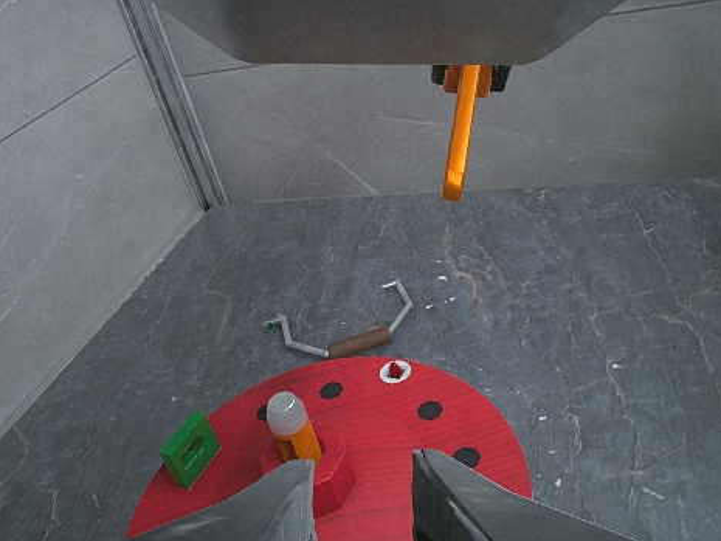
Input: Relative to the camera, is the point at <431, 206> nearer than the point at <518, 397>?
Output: Nope.
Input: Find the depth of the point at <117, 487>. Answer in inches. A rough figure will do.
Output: ~23 inches.
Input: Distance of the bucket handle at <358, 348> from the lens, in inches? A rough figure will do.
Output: ~25 inches.
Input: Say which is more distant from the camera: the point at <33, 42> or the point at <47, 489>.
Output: The point at <33, 42>.
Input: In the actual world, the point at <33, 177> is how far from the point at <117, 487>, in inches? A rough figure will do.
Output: ~14 inches.
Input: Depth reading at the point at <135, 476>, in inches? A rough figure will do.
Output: ~23 inches.
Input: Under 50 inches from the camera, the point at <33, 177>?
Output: Yep.
